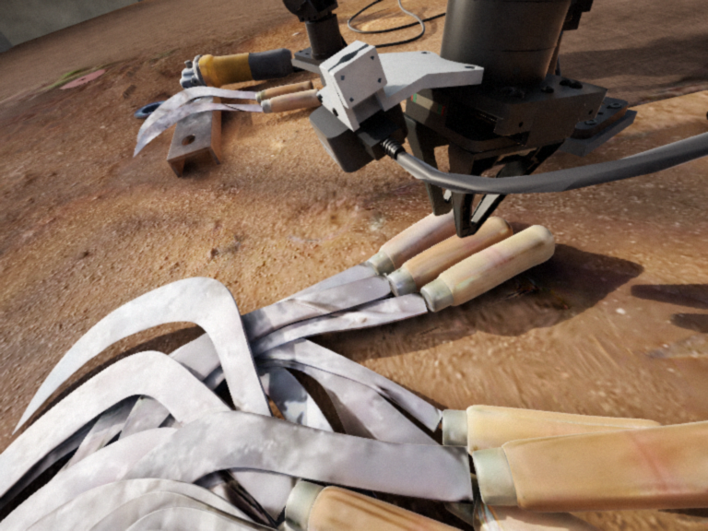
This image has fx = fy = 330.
- Measure the straight-line distance from the rusty metal bar seen at (210, 122) to the sickle seen at (298, 456). No need to be exact.
- About 0.63 m, straight-line.
- Measure the straight-line distance from the surface at (659, 301) to the surface at (365, 369). No need to be exact.
- About 0.22 m, straight-line.
- Measure the straight-line distance from the surface at (124, 211) to the surface at (117, 101). No need to be exact.
- About 0.63 m, straight-line.
- Measure the straight-line distance from the surface at (97, 115) to the surface at (516, 469). No need to be exact.
- About 1.17 m, straight-line.
- Between the rusty metal bar seen at (210, 122) and the surface at (117, 101), which is further from where the shot was taken?
- The surface at (117, 101) sits farther back.
